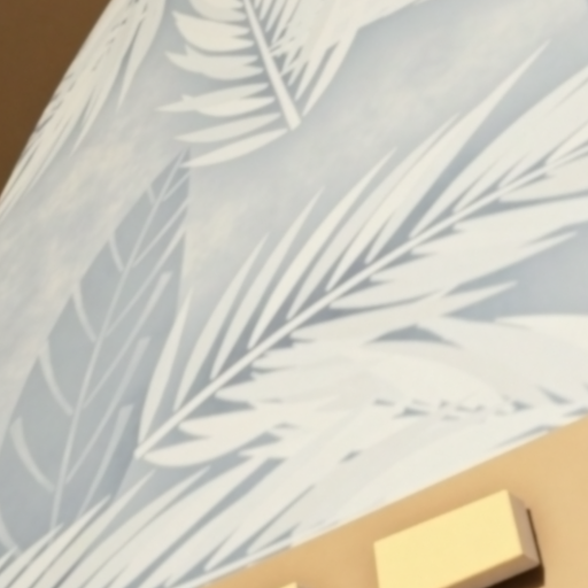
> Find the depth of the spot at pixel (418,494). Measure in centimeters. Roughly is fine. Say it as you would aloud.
Fifteen centimetres.
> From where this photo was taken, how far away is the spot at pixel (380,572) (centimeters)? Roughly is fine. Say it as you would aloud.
Fourteen centimetres.
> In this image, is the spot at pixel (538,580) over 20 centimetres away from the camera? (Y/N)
N.
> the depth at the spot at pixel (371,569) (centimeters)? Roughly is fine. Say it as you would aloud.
Fifteen centimetres.
